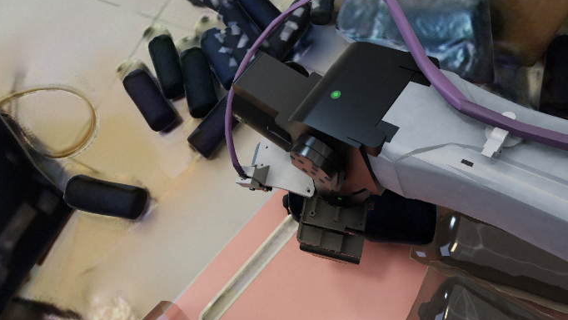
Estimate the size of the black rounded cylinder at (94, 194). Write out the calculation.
True size ≈ 16.6 cm
Edge pixels: (65, 188), (144, 206)
Size in the image = √((144 - 65)² + (206 - 188)²) = 81 px
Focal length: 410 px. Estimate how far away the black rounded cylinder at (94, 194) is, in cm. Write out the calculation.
Depth = focal length · true size / size in the image = 410 · 16.6 / 81 = 84.0 cm
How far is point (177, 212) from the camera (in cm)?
83.5
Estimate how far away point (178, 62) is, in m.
0.932
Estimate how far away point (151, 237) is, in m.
0.825
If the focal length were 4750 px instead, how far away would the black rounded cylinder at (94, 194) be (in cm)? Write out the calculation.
Depth = focal length · true size / size in the image = 4750 · 16.6 / 81 = 973.5 cm
